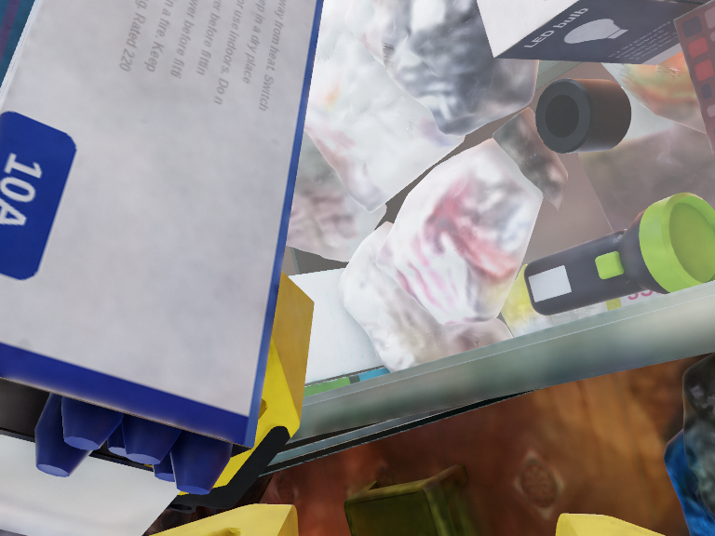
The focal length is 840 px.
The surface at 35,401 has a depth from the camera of 6.1 in.
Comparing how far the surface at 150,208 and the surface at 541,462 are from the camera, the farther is the surface at 541,462.
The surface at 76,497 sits 6.5 in from the camera.
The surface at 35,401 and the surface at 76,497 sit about 0.9 in from each other.
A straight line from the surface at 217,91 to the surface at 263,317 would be 1.9 in long.
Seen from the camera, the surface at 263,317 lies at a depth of 6.3 in.
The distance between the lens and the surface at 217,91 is 6.8 in.
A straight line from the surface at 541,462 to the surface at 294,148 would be 47.8 in long.
